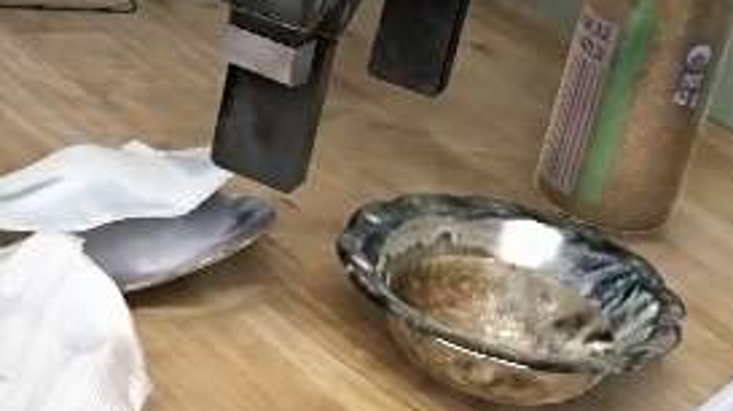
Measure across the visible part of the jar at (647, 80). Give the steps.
Real span ≈ 4.6 cm
Edge pixels: (569, 57), (711, 100)
Span in pixels = sqrt((711 - 569)^2 + (100 - 57)^2) = 148 px
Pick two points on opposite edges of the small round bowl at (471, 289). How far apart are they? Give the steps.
Real span ≈ 8.6 cm
Edge pixels: (336, 247), (668, 352)
Span in pixels = sqrt((668 - 336)^2 + (352 - 247)^2) = 348 px
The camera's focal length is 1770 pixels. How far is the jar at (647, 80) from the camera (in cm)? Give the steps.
Distance from the camera = focal length * real span / span in pixels = 1770 * 4.6 / 148 = 55.0 cm
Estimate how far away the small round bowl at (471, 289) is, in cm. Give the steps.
Distance from the camera = focal length * real span / span in pixels = 1770 * 8.6 / 348 = 43.7 cm
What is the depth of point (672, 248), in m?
0.56
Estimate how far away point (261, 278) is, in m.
0.48
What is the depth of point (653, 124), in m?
0.54
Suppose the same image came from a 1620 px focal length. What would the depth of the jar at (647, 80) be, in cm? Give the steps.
Distance from the camera = focal length * real span / span in pixels = 1620 * 4.6 / 148 = 50.4 cm
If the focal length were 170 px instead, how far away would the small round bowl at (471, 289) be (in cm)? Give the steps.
Distance from the camera = focal length * real span / span in pixels = 170 * 8.6 / 348 = 4.2 cm
